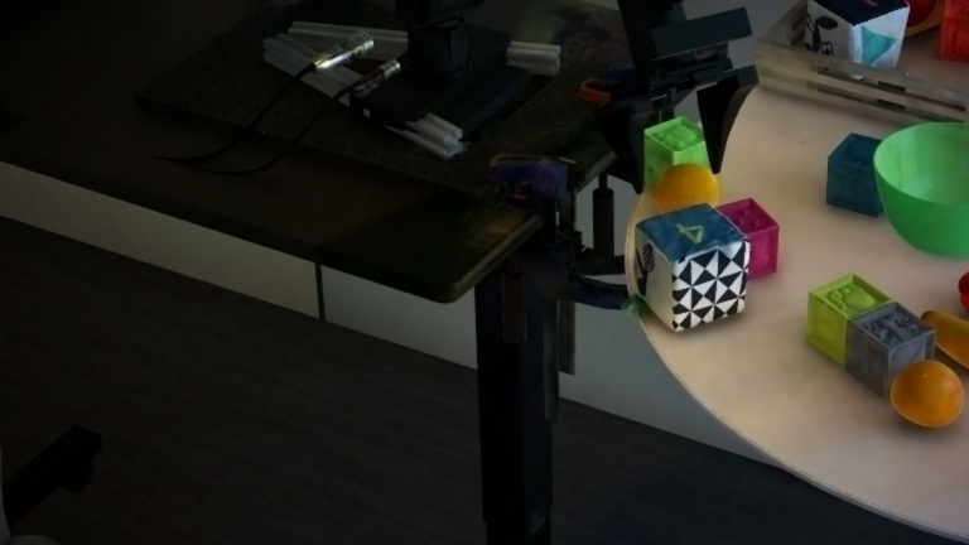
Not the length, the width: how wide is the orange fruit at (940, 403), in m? 0.06
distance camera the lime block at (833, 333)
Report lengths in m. 2.27
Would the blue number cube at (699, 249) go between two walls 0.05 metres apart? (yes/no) No.
